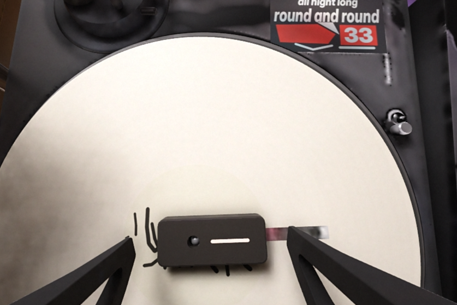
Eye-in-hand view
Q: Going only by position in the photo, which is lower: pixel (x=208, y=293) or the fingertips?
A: pixel (x=208, y=293)
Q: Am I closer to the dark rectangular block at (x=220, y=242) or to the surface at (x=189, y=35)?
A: the dark rectangular block at (x=220, y=242)
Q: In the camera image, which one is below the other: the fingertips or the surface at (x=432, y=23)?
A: the fingertips
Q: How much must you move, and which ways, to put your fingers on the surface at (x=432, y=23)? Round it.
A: 17 cm to the right / 13 cm up / 8 cm forward
